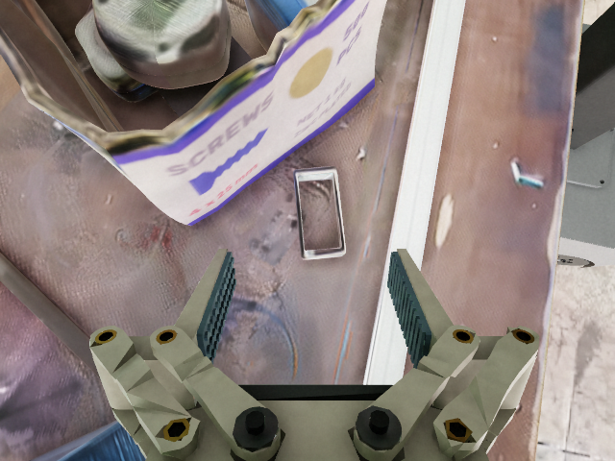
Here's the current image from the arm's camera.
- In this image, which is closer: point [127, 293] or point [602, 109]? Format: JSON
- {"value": "point [127, 293]"}
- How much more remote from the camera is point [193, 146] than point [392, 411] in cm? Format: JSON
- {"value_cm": 5.2}
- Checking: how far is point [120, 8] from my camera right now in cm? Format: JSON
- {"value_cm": 18.9}
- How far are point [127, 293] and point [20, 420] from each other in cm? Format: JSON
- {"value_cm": 9.3}
